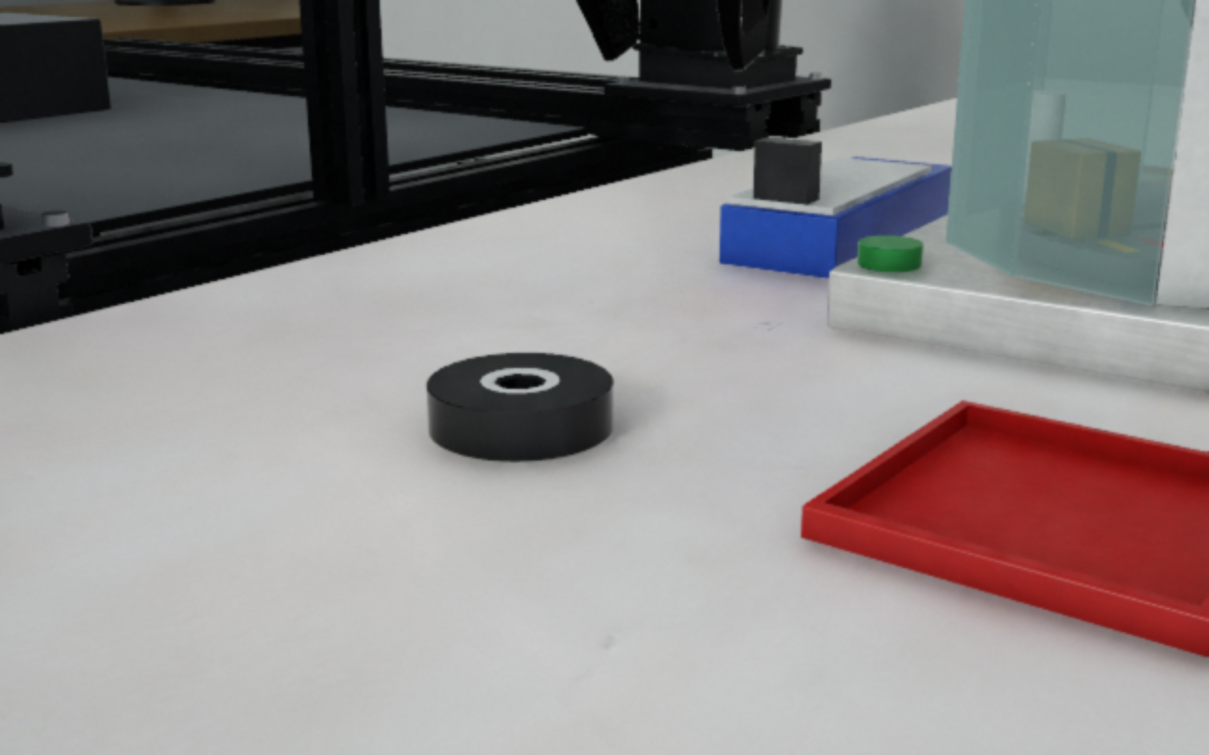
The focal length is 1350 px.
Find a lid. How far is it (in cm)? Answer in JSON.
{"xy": [459, 401], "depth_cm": 36.0}
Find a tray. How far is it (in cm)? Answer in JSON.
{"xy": [1017, 508], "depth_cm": 32.0}
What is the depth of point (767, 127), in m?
0.962
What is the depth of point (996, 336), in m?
0.437
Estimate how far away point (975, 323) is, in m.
0.440
